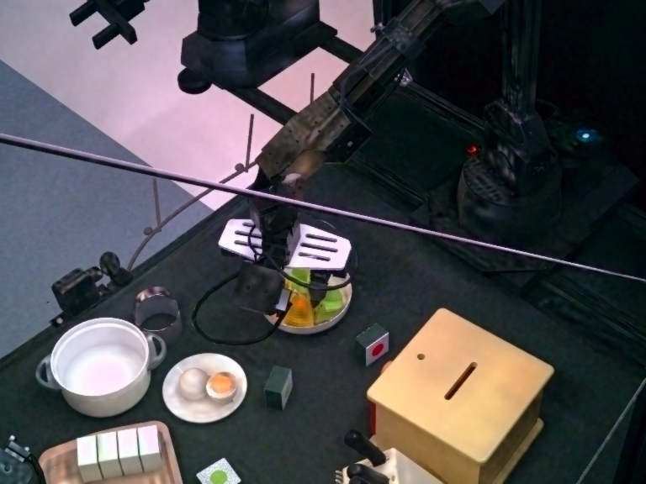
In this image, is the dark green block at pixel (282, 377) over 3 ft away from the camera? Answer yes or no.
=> yes
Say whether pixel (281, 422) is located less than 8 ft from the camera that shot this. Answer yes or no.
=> yes
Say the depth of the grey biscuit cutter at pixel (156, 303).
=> 4.7 ft
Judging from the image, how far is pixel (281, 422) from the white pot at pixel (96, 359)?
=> 0.8 ft
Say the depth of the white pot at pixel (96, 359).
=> 4.6 ft
